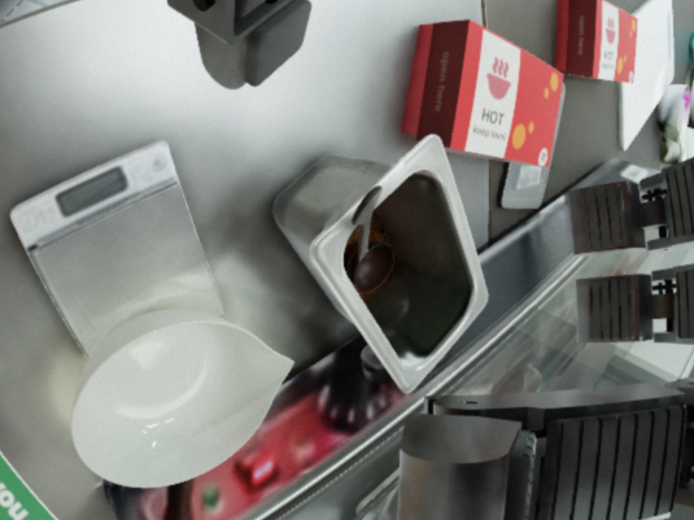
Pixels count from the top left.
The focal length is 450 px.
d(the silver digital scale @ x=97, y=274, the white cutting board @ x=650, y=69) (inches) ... 39
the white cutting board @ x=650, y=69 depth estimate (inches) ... 28
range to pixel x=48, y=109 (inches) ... 8
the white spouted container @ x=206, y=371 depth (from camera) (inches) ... 13
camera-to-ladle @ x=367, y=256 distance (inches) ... 15
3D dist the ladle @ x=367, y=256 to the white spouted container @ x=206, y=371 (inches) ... 6
